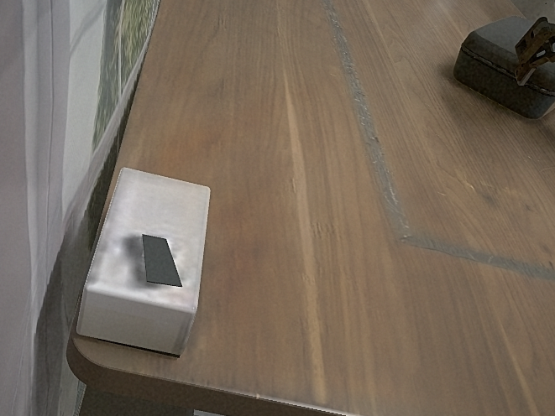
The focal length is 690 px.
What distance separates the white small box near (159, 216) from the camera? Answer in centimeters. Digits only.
48.9
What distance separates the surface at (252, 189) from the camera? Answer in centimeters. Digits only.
64.2
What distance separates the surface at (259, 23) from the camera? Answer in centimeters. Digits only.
98.9
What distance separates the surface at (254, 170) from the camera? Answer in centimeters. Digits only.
66.9
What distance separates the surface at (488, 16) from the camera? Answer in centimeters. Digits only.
141.0
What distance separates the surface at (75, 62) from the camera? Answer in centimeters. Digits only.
46.0
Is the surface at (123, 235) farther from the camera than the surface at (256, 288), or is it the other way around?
surface at (256, 288)
